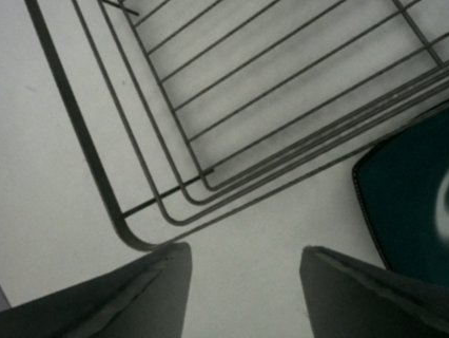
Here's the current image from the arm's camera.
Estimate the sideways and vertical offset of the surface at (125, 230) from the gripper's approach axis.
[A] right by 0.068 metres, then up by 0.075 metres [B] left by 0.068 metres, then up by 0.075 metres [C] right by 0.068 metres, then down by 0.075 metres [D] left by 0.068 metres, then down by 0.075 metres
D
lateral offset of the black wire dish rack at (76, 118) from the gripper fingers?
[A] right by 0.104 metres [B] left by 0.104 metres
B
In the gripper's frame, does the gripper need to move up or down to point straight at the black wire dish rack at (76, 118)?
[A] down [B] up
A
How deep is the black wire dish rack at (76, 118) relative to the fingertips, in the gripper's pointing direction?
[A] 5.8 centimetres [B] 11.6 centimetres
B
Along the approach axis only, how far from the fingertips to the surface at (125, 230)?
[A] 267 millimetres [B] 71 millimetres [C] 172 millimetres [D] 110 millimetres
B
